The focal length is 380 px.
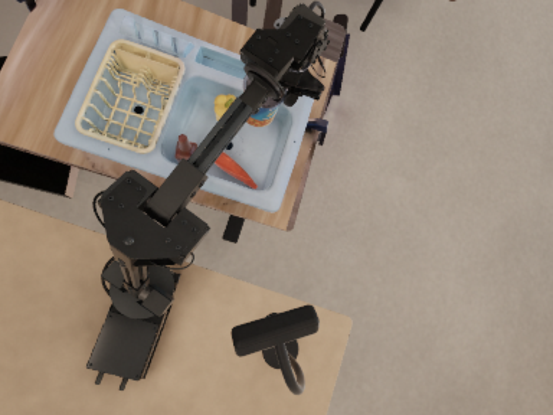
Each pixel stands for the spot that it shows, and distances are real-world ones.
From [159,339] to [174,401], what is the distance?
0.120 metres

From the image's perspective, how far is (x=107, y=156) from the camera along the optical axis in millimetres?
647

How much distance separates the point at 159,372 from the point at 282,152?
1.519 feet

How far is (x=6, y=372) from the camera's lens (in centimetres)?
68.0

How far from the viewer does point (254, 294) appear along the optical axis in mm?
755

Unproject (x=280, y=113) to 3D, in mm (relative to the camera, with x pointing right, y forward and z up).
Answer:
(8, 731, 182)

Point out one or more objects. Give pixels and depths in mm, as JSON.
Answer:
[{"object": "light blue sink", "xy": [196, 120], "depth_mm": 738}, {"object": "orange red carrot", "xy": [223, 157], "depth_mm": 704}, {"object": "dark blue clamp", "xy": [313, 123], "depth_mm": 755}, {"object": "yellow dish rack", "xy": [160, 69], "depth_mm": 689}]

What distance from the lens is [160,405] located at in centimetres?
70.2

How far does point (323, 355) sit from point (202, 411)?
248mm

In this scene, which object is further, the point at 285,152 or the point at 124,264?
the point at 285,152

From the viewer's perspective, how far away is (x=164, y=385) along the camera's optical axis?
2.324ft

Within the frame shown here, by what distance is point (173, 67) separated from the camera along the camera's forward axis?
0.699 m

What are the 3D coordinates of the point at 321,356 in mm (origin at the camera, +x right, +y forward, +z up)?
(91, 753, -299)

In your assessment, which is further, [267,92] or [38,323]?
[38,323]

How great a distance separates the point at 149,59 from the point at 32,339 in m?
0.528

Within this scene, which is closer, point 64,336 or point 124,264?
point 124,264

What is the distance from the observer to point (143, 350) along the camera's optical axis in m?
0.657

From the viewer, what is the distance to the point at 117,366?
647mm
